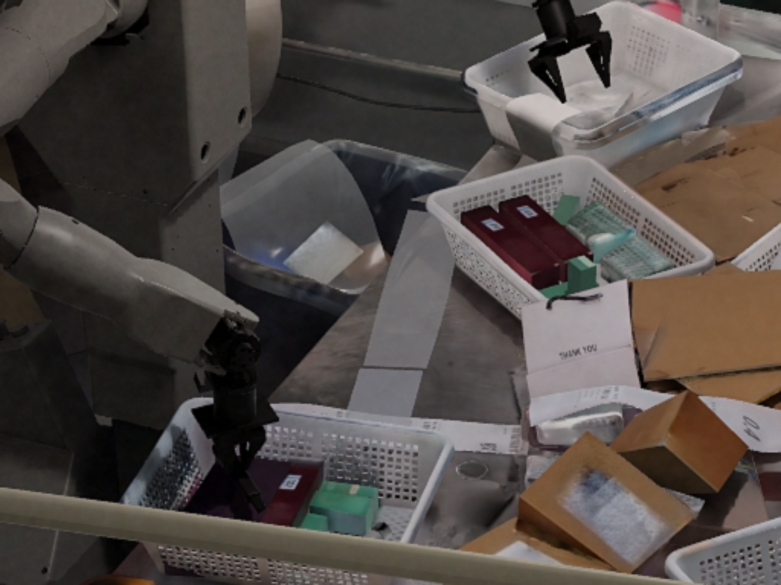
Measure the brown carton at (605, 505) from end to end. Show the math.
True span ≈ 19.0 cm
Endpoints: (546, 470), (668, 542)
Apparent span = √((668 - 546)² + (542 - 470)²) = 142 px
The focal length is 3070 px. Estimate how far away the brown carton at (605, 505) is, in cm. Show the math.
Depth = focal length × true span / apparent span = 3070 × 19.0 / 142 = 410.8 cm
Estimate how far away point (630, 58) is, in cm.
541.3
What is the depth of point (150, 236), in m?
4.54
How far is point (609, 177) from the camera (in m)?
4.92
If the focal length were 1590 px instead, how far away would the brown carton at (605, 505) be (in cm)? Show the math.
Depth = focal length × true span / apparent span = 1590 × 19.0 / 142 = 212.7 cm
